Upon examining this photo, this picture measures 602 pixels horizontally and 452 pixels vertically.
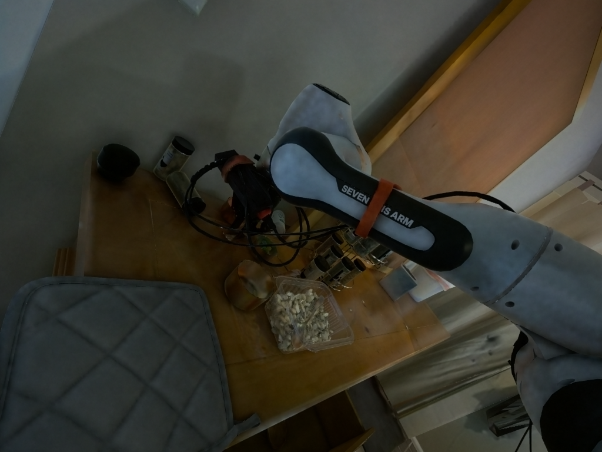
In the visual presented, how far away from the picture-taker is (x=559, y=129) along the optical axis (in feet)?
3.590

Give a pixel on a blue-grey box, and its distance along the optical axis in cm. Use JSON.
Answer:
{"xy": [397, 288], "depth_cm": 114.0}

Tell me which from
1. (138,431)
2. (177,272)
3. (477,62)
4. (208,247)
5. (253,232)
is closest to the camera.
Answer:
(138,431)

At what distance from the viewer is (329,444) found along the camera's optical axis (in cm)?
69.4

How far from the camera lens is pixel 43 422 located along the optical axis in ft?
0.660

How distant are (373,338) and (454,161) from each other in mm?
652

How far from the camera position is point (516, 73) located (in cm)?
70.4

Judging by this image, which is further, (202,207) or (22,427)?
(202,207)

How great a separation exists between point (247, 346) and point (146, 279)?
182 mm

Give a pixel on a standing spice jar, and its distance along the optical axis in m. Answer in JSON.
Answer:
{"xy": [161, 170], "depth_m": 0.521}

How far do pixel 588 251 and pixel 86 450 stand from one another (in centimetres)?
48.4

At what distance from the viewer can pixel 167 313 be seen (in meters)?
0.333

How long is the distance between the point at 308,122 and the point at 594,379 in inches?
16.10

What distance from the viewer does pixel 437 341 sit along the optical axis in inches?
48.37

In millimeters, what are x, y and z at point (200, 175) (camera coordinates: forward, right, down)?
(411, -163, -82)

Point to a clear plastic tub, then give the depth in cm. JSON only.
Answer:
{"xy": [338, 317], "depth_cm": 55.7}

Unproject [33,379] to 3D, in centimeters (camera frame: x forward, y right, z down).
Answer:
(21.2, -22.3, 12.8)

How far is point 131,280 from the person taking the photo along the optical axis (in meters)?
0.331

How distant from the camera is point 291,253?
0.735 m

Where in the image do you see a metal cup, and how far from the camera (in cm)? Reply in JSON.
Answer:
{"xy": [244, 280], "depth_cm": 50.7}

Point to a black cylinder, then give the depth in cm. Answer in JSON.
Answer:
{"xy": [123, 162], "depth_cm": 41.2}

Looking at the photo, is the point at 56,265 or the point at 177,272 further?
the point at 56,265
